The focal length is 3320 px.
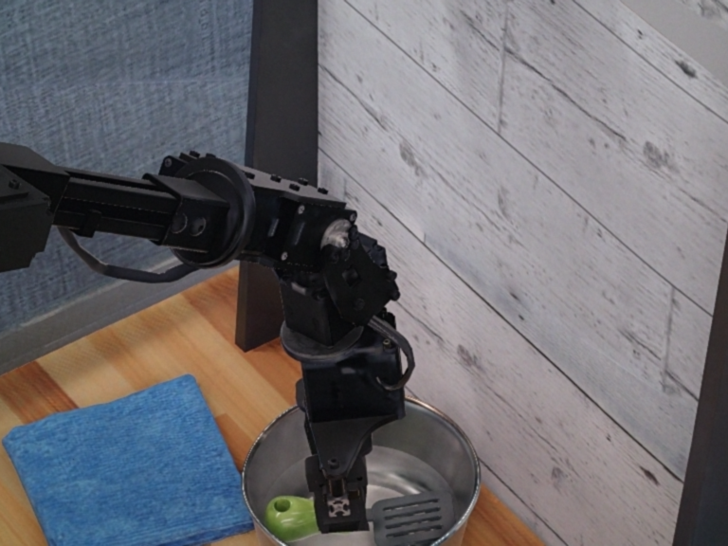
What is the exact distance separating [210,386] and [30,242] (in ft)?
1.470

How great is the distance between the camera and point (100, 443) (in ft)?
5.488

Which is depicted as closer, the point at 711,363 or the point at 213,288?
the point at 711,363

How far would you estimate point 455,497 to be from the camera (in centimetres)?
163.4

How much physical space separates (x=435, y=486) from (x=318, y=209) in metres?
0.228

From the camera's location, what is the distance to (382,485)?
1.660 m

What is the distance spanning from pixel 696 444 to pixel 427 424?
0.257 metres

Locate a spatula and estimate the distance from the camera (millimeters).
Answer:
(446, 502), 1629 millimeters

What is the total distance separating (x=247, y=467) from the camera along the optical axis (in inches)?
63.27

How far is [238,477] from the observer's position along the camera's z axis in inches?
65.14

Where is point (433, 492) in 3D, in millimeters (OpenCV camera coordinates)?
(34, 108, 1636)

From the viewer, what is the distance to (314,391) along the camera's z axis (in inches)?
60.88

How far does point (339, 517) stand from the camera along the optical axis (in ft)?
5.188

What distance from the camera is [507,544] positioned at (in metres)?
1.633

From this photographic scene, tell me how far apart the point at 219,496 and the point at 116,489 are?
5.2 cm

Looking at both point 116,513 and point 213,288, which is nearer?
point 116,513

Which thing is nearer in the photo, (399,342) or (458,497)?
(399,342)

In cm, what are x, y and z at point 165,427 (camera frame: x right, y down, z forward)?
(-10.1, 7.9, 168.1)
